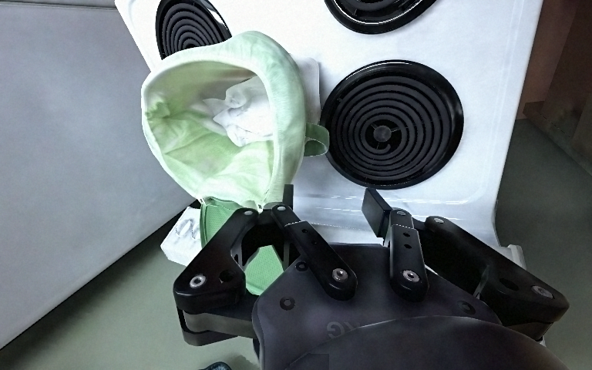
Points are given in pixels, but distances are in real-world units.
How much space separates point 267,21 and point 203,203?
34.6cm

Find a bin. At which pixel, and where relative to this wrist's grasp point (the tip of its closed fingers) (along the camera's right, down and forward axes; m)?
(166, 116), offset (-0.241, -0.121, 0.176)

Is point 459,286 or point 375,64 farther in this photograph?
point 375,64

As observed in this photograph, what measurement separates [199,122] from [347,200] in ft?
1.20

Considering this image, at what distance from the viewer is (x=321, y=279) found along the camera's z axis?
0.240ft

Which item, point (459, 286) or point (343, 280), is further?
point (459, 286)

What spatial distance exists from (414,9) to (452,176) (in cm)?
27.3

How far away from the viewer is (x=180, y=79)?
30.5 cm

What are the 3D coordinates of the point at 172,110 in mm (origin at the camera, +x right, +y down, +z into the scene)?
(-201, -121, 339)

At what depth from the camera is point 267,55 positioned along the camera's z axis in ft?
0.67

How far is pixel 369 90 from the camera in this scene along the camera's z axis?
35.7cm

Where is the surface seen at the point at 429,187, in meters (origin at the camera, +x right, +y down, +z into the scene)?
(0.264, 0.005, 0.411)

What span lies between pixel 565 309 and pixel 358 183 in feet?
1.34

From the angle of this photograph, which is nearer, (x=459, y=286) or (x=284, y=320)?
(x=284, y=320)

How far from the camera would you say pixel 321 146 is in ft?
1.15

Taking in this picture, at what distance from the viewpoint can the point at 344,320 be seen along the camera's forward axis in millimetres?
64

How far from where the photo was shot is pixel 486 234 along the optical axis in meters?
0.38

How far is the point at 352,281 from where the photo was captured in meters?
0.07
